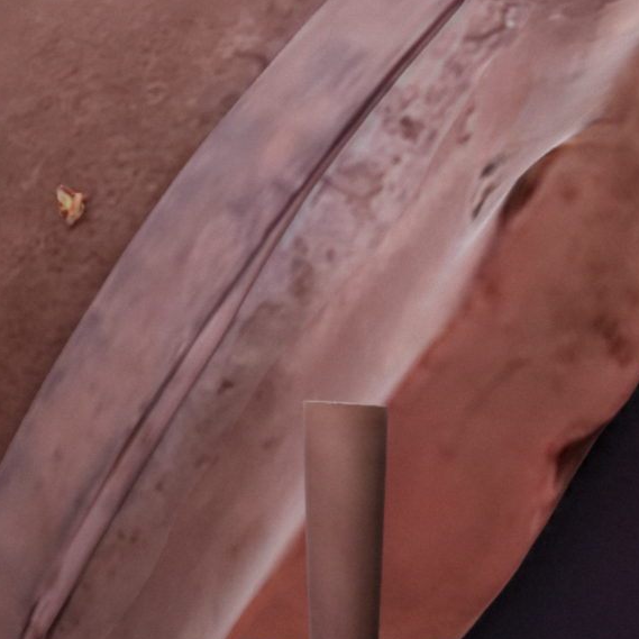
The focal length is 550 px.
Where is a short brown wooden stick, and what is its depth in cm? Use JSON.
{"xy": [336, 553], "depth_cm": 7.1}
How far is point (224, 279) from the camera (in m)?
0.264
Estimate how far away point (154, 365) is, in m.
0.268
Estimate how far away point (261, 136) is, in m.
0.255
